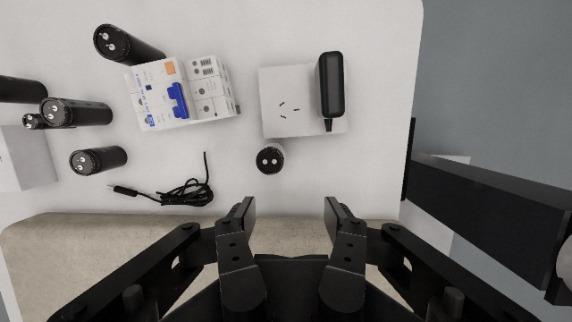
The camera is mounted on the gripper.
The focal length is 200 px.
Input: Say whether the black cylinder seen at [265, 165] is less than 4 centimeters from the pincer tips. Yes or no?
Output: No
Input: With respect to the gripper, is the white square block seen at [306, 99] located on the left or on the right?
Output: Right
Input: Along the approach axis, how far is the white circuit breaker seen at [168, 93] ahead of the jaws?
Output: 6 centimeters
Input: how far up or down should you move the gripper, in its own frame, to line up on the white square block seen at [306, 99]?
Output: Up 9 centimeters
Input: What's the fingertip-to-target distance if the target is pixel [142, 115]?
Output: 19 centimeters
